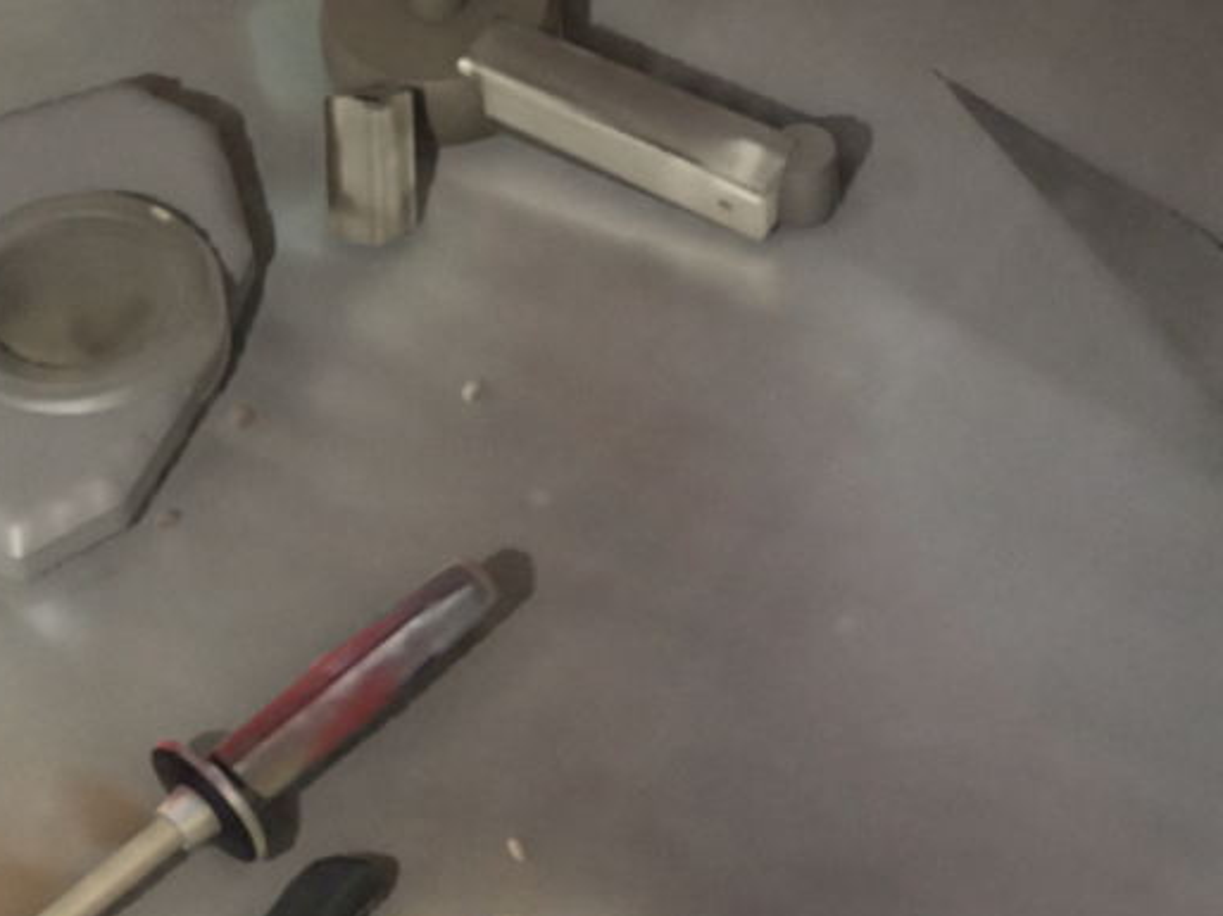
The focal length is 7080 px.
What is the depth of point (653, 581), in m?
2.43
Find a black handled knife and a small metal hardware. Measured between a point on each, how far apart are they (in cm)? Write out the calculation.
Black handled knife: pixel (1186, 298), depth ≈ 247.7 cm
Small metal hardware: pixel (498, 67), depth ≈ 252.7 cm
Offset across the image ≈ 25.4 cm
Depth offset = 252.7 - 247.7 = 5.0 cm
Total distance = √(offset across the image² + depth offset²) = √(25.4² + 5.0²) = 25.9 cm
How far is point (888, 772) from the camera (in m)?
2.37
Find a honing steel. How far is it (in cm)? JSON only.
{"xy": [317, 726], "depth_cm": 235.9}
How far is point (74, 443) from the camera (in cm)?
244.6
